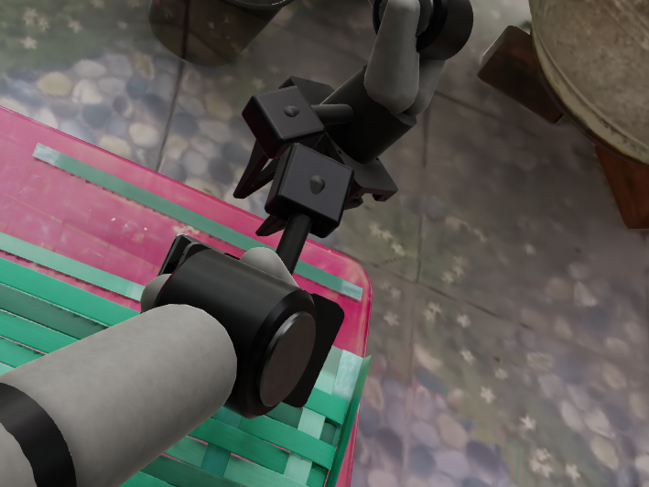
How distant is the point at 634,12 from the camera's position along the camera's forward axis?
1.858 m

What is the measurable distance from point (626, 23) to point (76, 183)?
3.461 feet

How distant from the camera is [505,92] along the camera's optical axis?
2.222 metres

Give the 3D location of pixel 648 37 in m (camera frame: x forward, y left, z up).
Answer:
(1.860, -0.441, 0.282)

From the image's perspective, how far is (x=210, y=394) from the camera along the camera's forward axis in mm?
558

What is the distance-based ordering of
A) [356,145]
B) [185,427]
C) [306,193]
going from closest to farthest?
[185,427]
[306,193]
[356,145]

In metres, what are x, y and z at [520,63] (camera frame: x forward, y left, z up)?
(2.175, -0.314, 0.289)

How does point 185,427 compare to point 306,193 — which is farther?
point 306,193

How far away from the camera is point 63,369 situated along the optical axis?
50.1cm

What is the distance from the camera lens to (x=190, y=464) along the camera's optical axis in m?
0.825

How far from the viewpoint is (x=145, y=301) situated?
623mm

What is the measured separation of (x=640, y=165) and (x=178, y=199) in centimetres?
122.7

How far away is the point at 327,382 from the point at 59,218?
0.903 ft

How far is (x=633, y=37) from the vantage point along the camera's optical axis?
1880mm

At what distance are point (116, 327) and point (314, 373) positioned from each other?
10.19 inches

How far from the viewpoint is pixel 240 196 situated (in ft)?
3.372

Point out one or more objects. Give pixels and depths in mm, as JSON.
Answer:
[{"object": "brick", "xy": [509, 49], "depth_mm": 2166}]

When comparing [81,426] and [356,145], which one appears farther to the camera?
[356,145]
